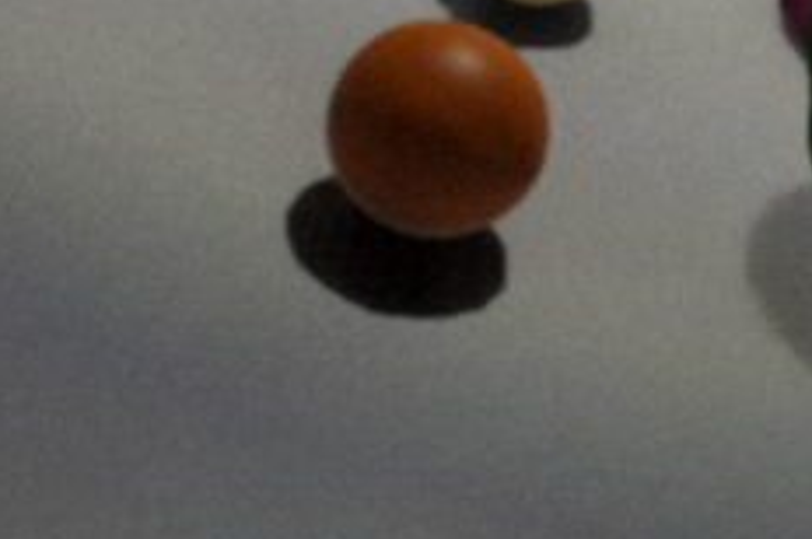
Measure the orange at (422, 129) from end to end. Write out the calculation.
True size ≈ 7.1 cm
Edge pixels: (325, 129), (548, 129)
Size in pixels = 548 - 325 = 223 px
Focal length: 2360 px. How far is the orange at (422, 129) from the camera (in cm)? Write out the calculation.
Depth = focal length × true size / size in pixels = 2360 × 7.1 / 223 = 75.1 cm
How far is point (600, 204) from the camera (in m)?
0.821
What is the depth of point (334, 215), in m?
0.787
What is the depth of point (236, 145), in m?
0.812
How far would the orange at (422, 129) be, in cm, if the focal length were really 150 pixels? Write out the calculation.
Depth = focal length × true size / size in pixels = 150 × 7.1 / 223 = 4.8 cm
